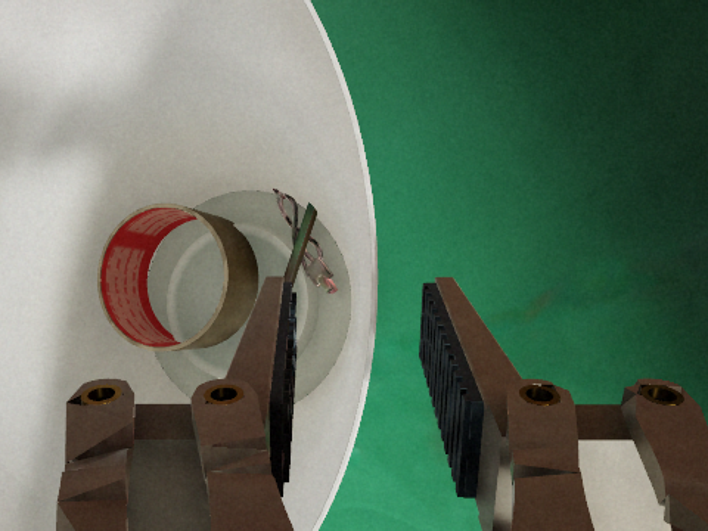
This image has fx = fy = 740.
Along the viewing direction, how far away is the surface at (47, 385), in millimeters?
about 384 mm
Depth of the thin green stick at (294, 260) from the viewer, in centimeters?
about 41.5 cm
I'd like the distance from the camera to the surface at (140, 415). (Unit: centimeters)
about 11.3 cm
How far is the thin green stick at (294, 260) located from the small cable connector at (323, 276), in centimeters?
about 1.9 cm
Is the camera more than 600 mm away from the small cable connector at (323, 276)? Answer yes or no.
no
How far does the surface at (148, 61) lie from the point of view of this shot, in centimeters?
about 33.0 cm
